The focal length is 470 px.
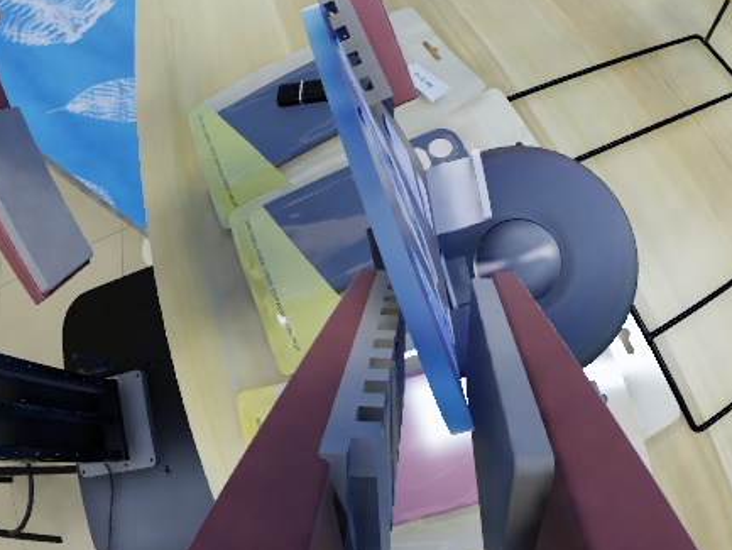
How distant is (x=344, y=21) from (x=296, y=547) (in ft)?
0.199

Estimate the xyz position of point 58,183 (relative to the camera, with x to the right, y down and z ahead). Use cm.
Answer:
(-108.0, -30.3, 139.1)

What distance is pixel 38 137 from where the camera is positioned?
0.662 meters

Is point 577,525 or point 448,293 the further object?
point 448,293

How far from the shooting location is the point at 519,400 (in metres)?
0.037

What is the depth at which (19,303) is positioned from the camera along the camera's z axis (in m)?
1.273

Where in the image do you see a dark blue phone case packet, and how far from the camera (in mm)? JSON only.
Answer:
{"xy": [252, 132], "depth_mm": 327}

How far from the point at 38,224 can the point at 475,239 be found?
0.140 m

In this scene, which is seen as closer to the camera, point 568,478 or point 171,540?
point 568,478

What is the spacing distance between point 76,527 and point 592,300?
1.420m

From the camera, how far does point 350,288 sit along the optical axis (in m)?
0.062

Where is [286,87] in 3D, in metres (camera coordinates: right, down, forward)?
(-0.061, -0.136, 0.325)

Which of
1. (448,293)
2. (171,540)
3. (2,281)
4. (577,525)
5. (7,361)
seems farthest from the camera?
(2,281)

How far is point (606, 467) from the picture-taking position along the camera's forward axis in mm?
27

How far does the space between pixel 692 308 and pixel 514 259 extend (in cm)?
16.6

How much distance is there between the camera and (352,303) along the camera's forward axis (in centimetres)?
5.7

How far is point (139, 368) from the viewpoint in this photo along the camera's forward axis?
778 mm

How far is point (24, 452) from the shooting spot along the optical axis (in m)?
0.475
